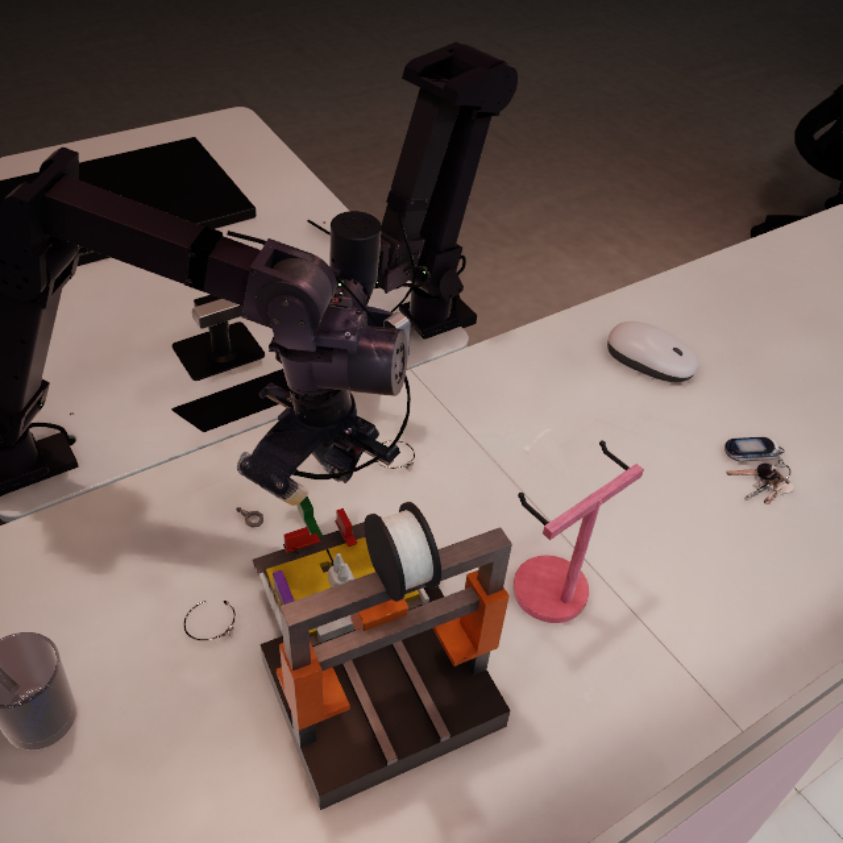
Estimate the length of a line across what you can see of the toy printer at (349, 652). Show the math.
True size ≈ 22.8 cm
Edge pixels: (261, 652), (489, 654)
Size in the image = sqrt((489 - 261)^2 + (654 - 652)^2) = 228 px
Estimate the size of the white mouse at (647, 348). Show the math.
True size ≈ 13.3 cm
Edge pixels: (610, 332), (696, 370)
Size in the image = sqrt((696 - 610)^2 + (370 - 332)^2) = 94 px
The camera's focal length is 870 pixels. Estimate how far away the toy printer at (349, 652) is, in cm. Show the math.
Distance from the camera = focal length * true size / size in the image = 870 * 22.8 / 228 = 87.0 cm
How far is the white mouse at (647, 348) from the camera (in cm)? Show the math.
Distance from the camera = focal length * true size / size in the image = 870 * 13.3 / 94 = 123.1 cm
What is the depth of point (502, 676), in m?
0.904
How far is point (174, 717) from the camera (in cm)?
85.5
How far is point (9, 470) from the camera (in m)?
1.030
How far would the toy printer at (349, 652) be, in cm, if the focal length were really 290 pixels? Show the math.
Distance from the camera = focal length * true size / size in the image = 290 * 22.8 / 228 = 29.0 cm
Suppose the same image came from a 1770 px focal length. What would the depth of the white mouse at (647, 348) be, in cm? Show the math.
Distance from the camera = focal length * true size / size in the image = 1770 * 13.3 / 94 = 250.4 cm
